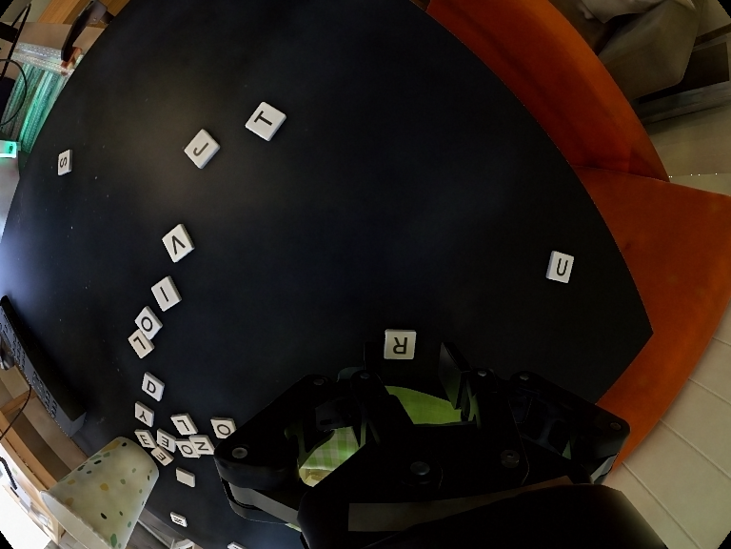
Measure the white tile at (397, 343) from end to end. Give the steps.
Real span ≈ 1.9 cm
Endpoints: (384, 343), (414, 344)
Span in the image = √((414 - 384)² + (344 - 343)²) = 30 px
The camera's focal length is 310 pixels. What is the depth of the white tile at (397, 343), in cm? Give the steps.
Distance = focal length · real span / span in the image = 310 · 1.9 / 30 = 19.6 cm
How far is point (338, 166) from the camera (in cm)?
16.8
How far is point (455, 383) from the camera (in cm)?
13.6
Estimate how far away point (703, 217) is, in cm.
27.6
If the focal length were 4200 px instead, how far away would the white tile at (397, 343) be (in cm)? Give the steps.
Distance = focal length · real span / span in the image = 4200 · 1.9 / 30 = 266.0 cm
